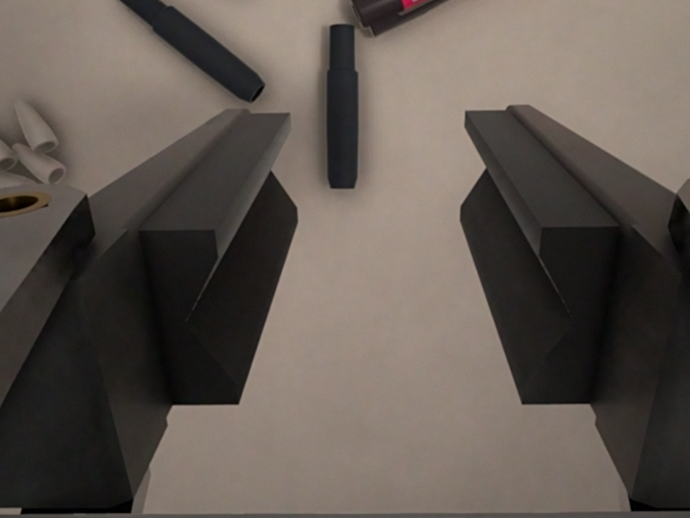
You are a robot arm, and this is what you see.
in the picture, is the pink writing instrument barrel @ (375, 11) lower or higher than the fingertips The pink writing instrument barrel @ (375, 11) is higher in the picture.
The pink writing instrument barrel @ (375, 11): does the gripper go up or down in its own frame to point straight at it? In the end effector's frame, pointing straight at the pink writing instrument barrel @ (375, 11) requires the gripper to move up.
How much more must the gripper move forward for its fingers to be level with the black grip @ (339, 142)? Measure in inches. Approx. 2.8 in.
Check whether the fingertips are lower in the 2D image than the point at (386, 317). Nope.
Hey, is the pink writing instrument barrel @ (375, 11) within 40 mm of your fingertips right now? Nope
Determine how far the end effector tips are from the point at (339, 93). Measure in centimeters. The gap is 7.7 cm.
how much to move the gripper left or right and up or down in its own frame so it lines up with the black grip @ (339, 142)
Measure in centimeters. You'd move 1.2 cm to the left and 1.4 cm down.
